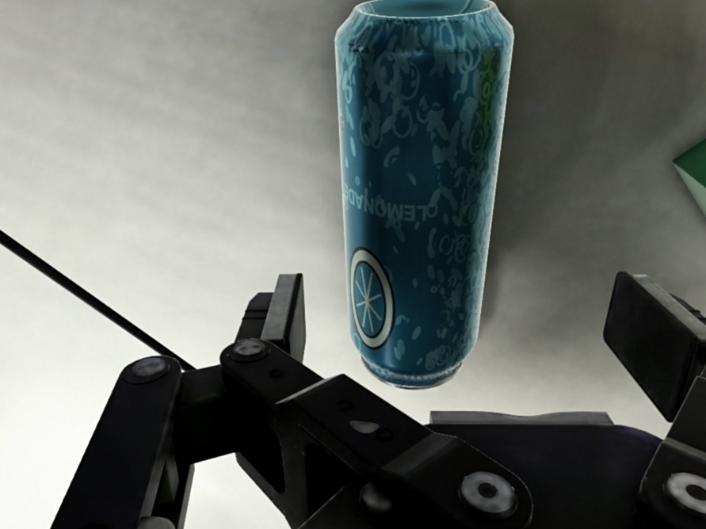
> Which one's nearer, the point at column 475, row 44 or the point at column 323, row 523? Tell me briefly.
Going with the point at column 323, row 523.
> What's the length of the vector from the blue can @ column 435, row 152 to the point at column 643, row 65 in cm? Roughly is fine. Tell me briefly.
Best guess: 12 centimeters.
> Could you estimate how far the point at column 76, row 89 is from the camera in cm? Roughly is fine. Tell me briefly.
About 25 centimeters from the camera.
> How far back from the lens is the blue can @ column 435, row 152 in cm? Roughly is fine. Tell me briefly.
Approximately 20 centimeters.
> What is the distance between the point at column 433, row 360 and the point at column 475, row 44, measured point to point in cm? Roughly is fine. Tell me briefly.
I'd say 14 centimeters.
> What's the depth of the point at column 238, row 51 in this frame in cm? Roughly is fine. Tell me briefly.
That's 24 centimeters.
